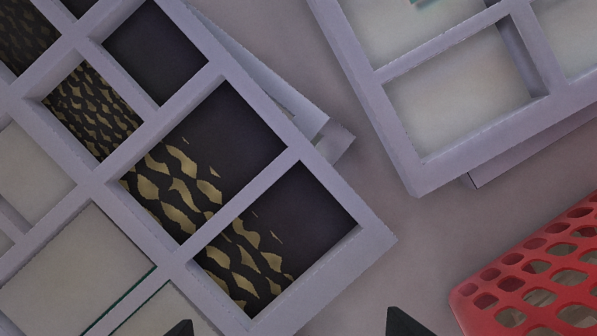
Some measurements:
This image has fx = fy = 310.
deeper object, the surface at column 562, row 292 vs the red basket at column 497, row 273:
the red basket at column 497, row 273
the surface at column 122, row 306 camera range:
181 mm
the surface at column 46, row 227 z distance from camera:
178 mm
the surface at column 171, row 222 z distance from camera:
191 mm
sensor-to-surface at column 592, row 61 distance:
204 mm
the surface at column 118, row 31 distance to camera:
184 mm
